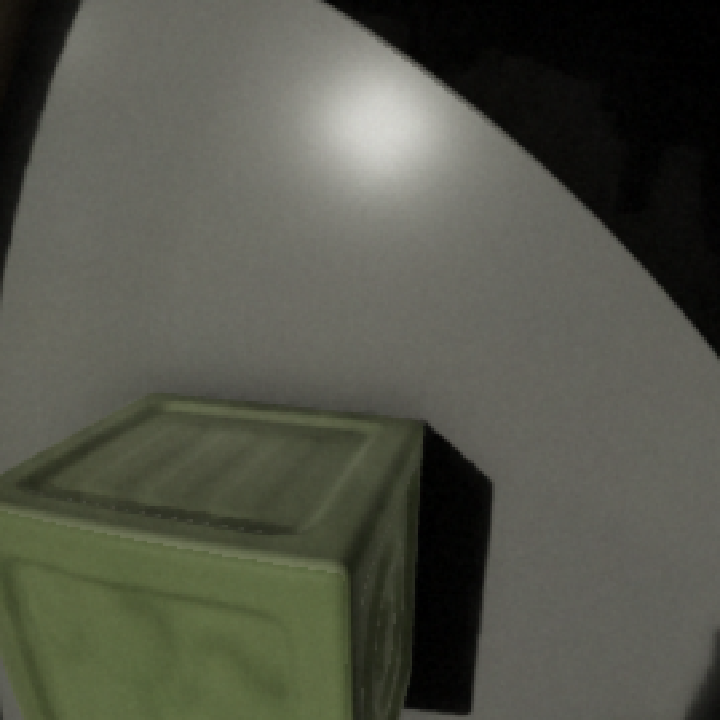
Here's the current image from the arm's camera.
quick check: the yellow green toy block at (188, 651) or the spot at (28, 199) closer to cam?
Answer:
The yellow green toy block at (188, 651)
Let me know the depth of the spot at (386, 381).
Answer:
Approx. 0.110 metres
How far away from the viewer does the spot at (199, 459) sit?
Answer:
Approx. 0.089 metres
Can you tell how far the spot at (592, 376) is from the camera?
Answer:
Approx. 0.101 metres
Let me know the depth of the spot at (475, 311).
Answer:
Approx. 0.104 metres
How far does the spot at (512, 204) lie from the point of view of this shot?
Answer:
Approx. 0.099 metres
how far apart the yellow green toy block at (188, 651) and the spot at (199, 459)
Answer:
Approx. 0.029 metres
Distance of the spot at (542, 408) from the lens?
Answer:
Approx. 0.104 metres
